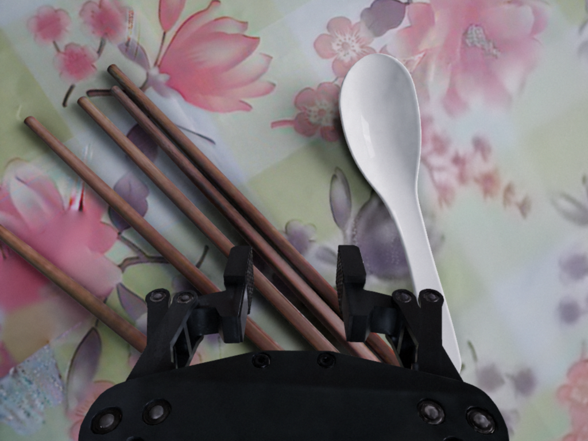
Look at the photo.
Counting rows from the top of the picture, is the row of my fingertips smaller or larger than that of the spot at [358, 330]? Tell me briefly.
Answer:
The row number is smaller for the fingertips.
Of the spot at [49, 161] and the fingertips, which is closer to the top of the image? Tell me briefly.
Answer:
The spot at [49, 161] is nearer the top of the image than the fingertips.
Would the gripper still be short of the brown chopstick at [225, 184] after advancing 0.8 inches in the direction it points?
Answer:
yes
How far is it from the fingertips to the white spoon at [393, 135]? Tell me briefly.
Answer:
Estimated at 3.5 inches.
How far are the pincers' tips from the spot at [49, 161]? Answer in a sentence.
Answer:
It measures 5.0 inches.
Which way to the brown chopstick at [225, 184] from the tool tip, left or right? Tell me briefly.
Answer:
The brown chopstick at [225, 184]? left.
